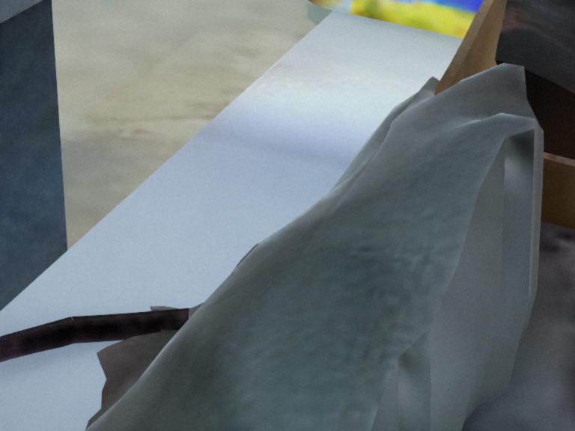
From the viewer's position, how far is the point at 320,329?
0.614 feet

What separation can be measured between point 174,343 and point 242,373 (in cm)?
3.0

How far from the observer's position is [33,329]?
256 mm

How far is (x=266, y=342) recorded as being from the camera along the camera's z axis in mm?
188

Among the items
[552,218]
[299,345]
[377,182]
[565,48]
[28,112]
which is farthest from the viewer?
[28,112]

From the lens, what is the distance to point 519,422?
191 millimetres

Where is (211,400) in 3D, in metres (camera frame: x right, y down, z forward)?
(-0.013, 0.033, 0.183)

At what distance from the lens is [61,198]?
0.78 meters

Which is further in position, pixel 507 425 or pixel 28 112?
pixel 28 112

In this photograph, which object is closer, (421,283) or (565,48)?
(421,283)

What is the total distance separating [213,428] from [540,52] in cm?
18.1

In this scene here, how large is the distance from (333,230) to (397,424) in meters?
0.04

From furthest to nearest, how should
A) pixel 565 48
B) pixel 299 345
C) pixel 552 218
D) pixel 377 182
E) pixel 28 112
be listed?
pixel 28 112, pixel 565 48, pixel 552 218, pixel 377 182, pixel 299 345

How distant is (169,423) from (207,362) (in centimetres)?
1.3

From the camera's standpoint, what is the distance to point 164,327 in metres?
0.27

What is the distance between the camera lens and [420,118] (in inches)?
9.48

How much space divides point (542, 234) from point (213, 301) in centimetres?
8.5

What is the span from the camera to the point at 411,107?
0.26 m

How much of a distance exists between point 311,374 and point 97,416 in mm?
81

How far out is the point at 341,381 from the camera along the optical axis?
0.18m

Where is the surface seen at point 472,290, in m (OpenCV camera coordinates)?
(0.034, 0.014, 0.192)

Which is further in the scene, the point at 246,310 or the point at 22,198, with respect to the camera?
the point at 22,198

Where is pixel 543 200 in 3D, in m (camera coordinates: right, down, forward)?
(0.062, -0.004, 0.249)
